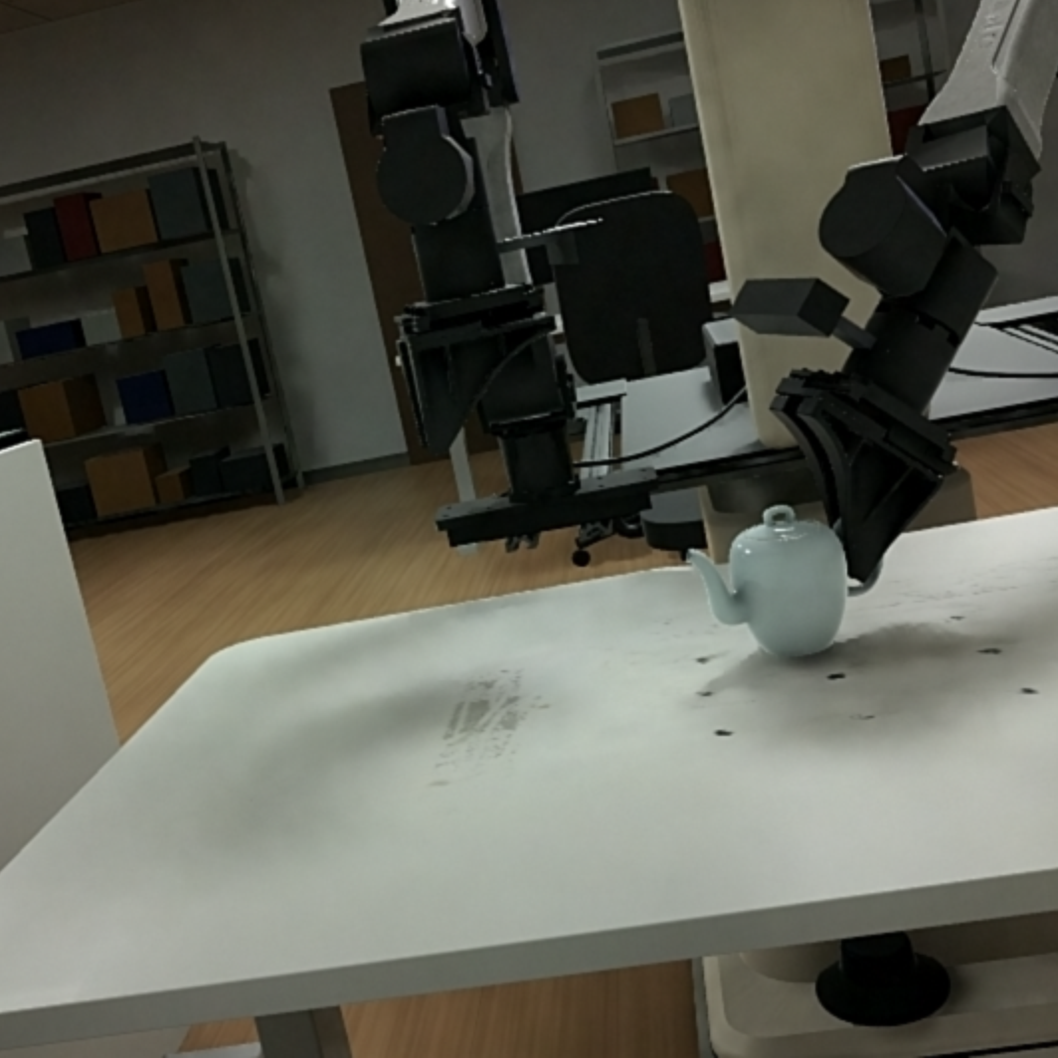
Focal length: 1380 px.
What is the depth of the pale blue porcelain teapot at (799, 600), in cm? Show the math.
Physical span: about 7.6 cm
Opposite edges: (778, 539), (818, 652)
Span in pixels = sqrt((818 - 778)^2 + (652 - 539)^2) = 120 px
Distance = focal length * physical span / span in pixels = 1380 * 7.6 / 120 = 87.4 cm
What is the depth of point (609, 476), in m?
1.252
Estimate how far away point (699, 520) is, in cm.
254.1
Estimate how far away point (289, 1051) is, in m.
0.895
